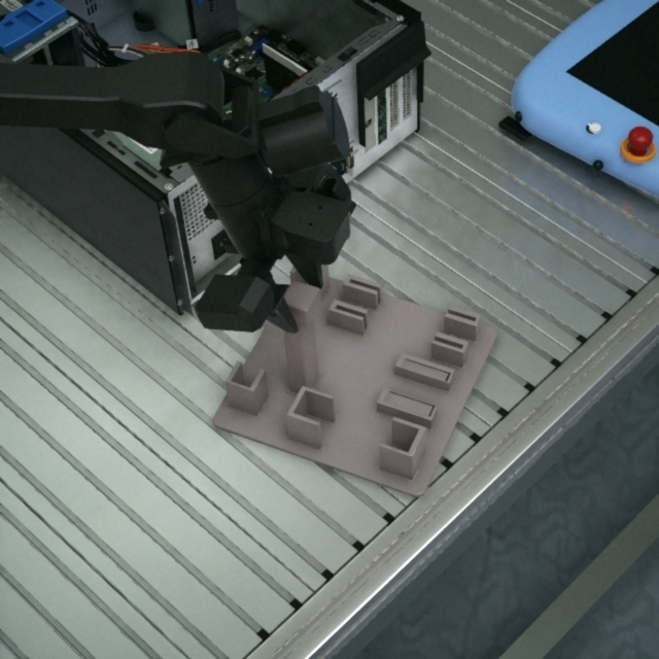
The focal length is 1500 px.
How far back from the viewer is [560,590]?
2.171 m

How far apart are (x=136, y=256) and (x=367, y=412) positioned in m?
0.286

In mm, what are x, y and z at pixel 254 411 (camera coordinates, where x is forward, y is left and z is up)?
(1430, 71, -78)

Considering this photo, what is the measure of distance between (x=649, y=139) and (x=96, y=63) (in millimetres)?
611

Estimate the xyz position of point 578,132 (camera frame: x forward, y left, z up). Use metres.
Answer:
(1.598, -0.266, 0.211)

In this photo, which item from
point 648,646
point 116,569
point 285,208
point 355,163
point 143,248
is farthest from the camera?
point 648,646

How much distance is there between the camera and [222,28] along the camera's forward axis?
5.726ft

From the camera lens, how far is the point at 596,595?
1952 millimetres

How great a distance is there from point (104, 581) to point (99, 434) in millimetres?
167

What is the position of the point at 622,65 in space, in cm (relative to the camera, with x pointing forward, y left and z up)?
(165.8, -32.5, 29.3)

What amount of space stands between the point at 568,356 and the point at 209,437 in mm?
362

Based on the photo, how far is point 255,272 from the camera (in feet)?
4.214

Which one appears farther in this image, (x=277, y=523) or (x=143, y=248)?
(x=143, y=248)

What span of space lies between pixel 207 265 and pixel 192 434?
0.194 meters

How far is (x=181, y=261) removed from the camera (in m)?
1.448

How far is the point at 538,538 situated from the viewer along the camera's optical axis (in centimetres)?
222.5

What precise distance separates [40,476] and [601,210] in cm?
64.5

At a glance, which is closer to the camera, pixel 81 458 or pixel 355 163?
pixel 81 458

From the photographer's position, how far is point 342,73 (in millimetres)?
1496

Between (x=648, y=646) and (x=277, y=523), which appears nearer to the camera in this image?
(x=277, y=523)

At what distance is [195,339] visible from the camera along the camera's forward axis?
150.5cm

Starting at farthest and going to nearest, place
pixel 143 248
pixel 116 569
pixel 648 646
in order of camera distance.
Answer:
1. pixel 648 646
2. pixel 143 248
3. pixel 116 569

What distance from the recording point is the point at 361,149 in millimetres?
1605
